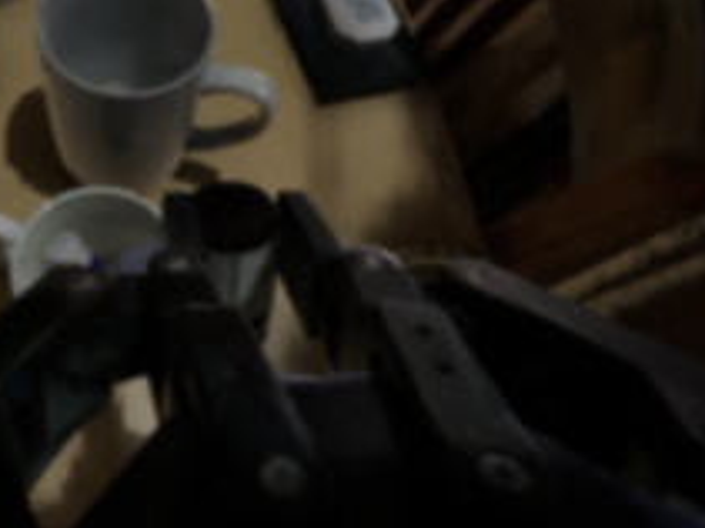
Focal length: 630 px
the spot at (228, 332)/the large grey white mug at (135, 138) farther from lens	The large grey white mug at (135, 138)
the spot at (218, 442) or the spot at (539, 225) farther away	The spot at (539, 225)
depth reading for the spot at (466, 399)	9.6 cm
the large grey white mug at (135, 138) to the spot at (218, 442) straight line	25.4 cm
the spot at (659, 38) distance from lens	41.3 cm
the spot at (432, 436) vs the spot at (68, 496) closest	The spot at (432, 436)
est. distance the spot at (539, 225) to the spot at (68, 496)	31.3 cm
